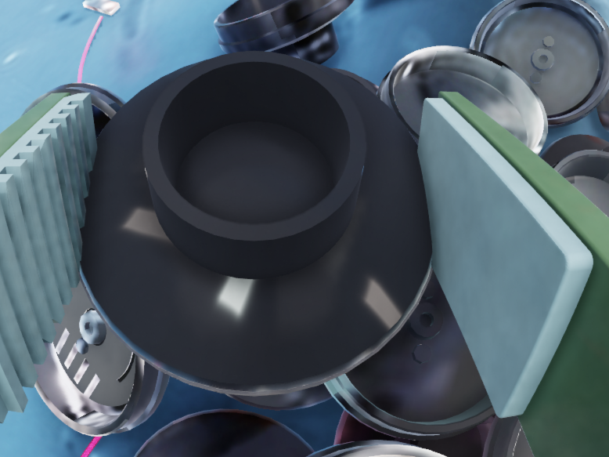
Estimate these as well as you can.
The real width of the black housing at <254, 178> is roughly 54mm.
